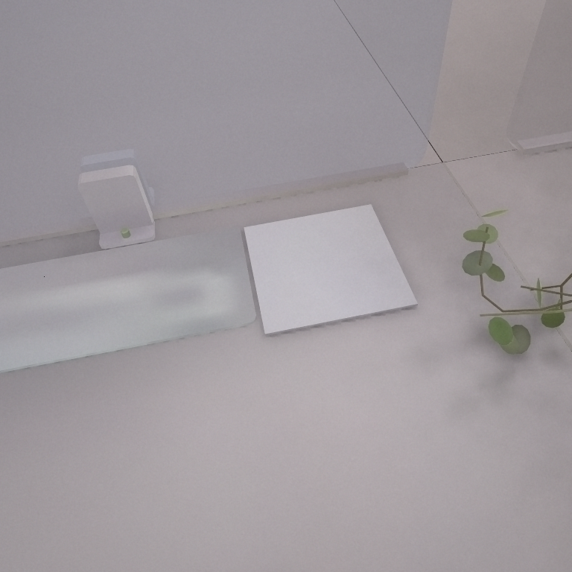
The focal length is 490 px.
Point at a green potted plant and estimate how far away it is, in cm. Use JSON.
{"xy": [483, 264], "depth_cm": 23.7}
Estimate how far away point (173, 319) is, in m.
0.28
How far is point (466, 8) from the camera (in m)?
0.53
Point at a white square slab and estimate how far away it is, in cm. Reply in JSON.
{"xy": [292, 257], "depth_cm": 30.7}
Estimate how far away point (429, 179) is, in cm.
35.0
